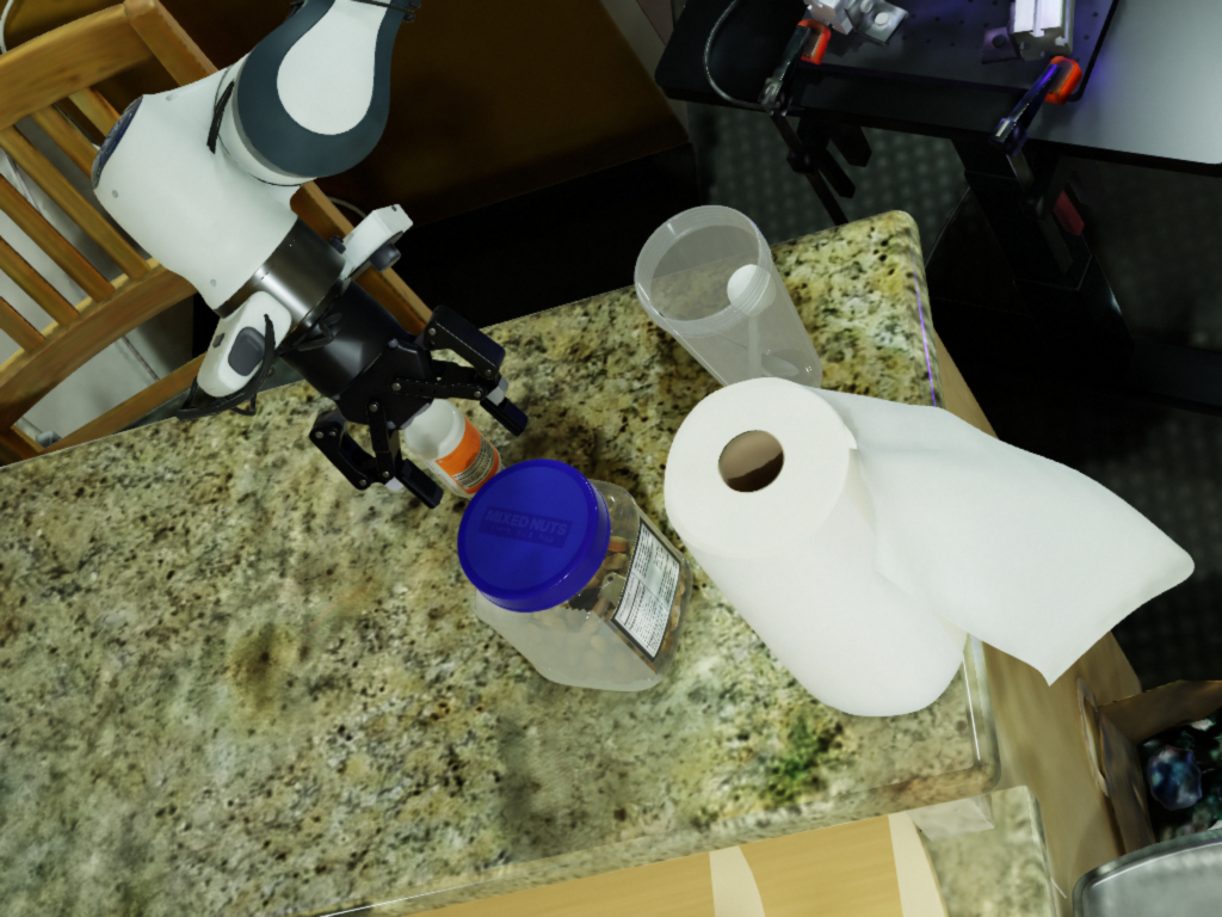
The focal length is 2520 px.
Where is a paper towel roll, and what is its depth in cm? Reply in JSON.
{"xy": [834, 564], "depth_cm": 163.7}
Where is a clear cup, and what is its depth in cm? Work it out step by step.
Location: (702, 259)
Edge pixels: (671, 335), (783, 284)
Apparent size = sqrt((783 - 671)**2 + (335 - 284)**2) = 123 px
True size ~ 9.6 cm
Depth = focal length * true size / apparent size = 2520 * 9.6 / 123 = 196.7 cm
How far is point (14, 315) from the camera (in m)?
2.65
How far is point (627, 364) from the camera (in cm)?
206.9
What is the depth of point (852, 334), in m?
2.00
